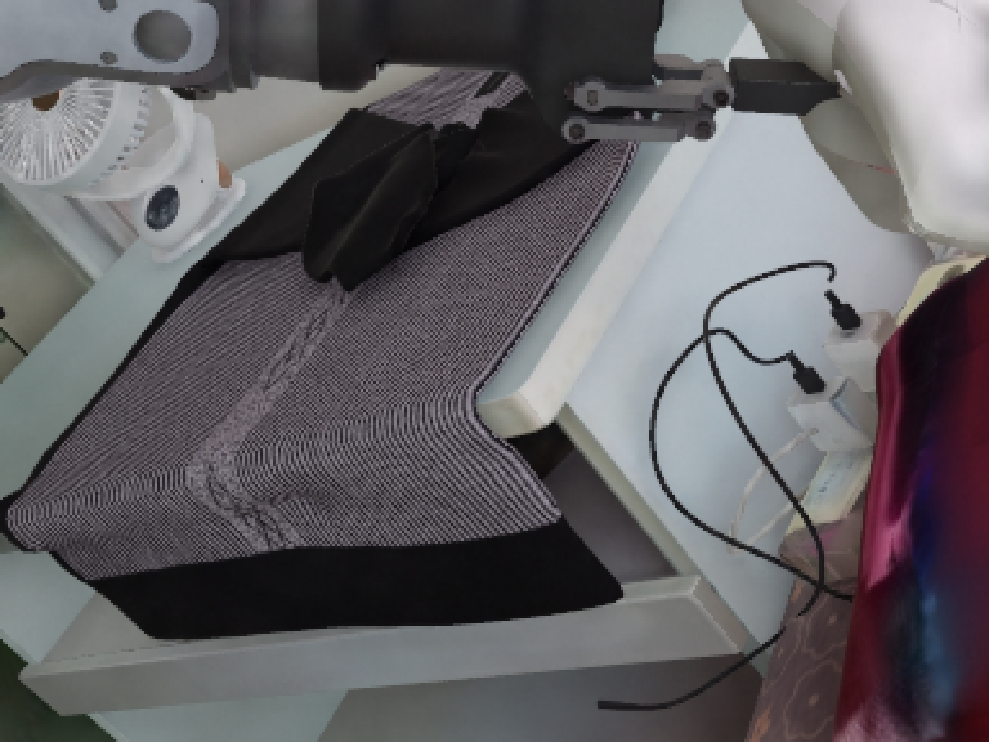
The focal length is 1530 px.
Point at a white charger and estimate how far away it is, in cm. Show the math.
Pixel: (851, 418)
Endpoints: (789, 353), (860, 447)
Size in the image = sqrt((860 - 789)^2 + (447 - 353)^2) = 118 px
Physical size ≈ 6.8 cm
Distance = focal length * physical size / size in the image = 1530 * 6.8 / 118 = 88.2 cm
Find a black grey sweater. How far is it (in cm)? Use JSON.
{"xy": [220, 459], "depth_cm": 88.7}
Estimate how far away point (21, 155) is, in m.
1.297
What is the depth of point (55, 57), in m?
0.452
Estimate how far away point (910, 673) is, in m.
0.595
